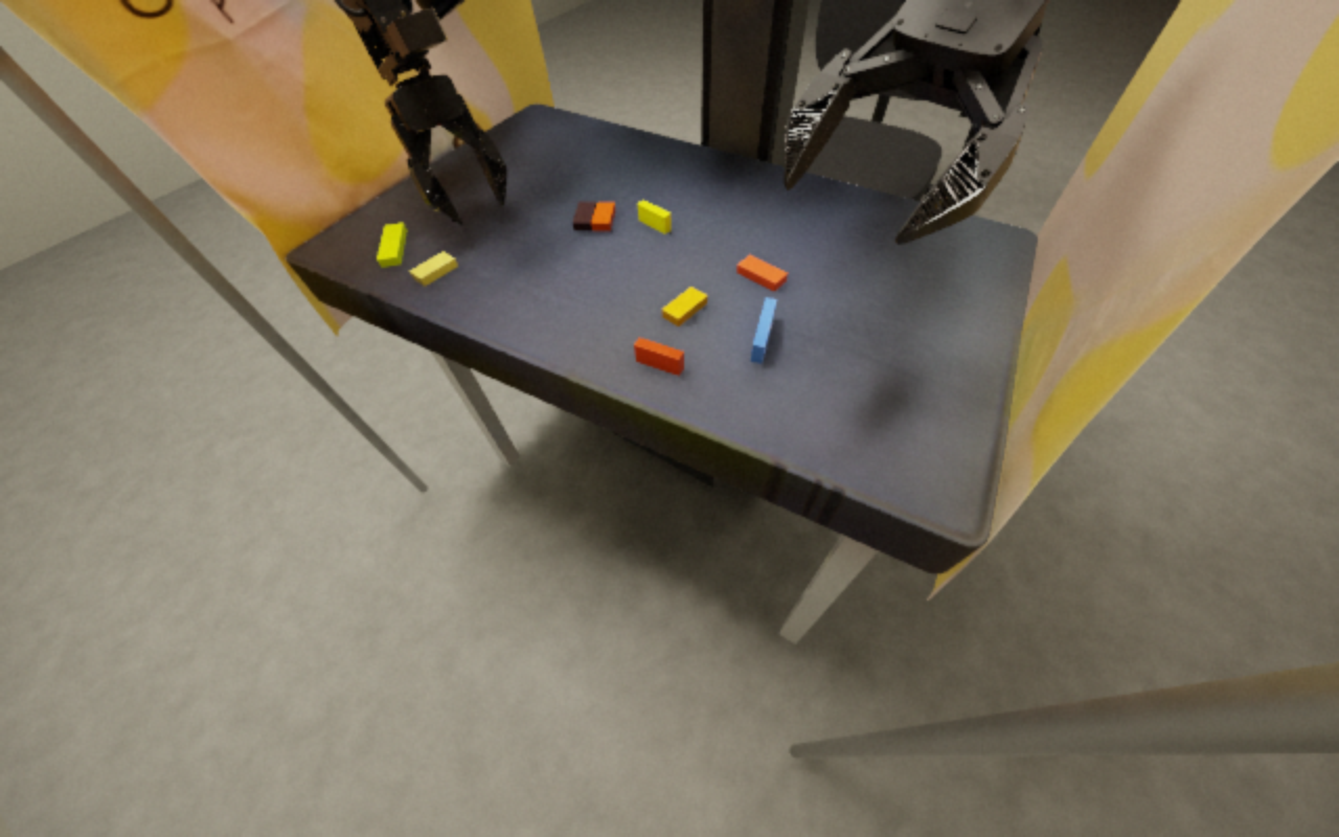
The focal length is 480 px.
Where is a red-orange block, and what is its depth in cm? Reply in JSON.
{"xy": [674, 358], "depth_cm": 53.2}
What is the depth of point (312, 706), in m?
1.02
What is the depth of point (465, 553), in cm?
121.0
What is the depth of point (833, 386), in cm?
53.6
